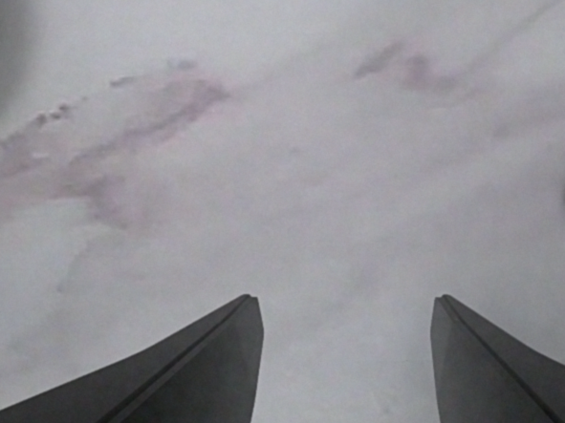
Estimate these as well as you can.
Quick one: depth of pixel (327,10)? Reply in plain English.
9.9 inches or so.
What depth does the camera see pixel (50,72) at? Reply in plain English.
Approximately 10.8 inches.
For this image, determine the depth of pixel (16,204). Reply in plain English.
Depth: 11.2 inches.
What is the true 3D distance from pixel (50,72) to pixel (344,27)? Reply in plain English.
Roughly 5.1 inches.
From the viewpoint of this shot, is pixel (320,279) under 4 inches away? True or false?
False
